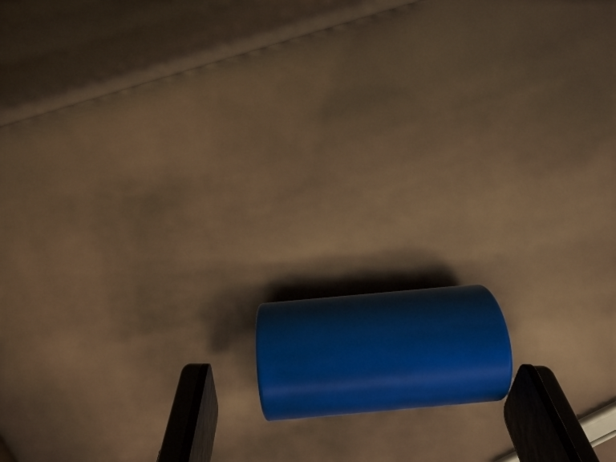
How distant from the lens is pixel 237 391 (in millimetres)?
139

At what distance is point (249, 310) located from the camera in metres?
0.131

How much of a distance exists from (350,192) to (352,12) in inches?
1.81

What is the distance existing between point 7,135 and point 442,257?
0.115 m

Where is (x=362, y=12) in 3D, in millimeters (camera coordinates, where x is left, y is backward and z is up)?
(-11, -94, 44)

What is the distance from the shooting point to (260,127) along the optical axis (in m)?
0.115

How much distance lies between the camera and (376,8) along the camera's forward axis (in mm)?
94

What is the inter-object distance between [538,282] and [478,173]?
0.123ft

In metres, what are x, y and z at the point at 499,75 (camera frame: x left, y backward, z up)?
(-0.047, -0.113, 0.038)

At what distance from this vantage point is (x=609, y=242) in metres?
0.128

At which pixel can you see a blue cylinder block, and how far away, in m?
(439, 339), 0.105 m

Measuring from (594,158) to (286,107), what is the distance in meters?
0.081

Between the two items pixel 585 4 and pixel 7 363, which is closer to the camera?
pixel 585 4

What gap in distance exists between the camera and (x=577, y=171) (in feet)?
0.398

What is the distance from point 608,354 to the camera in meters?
0.140

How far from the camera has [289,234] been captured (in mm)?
124
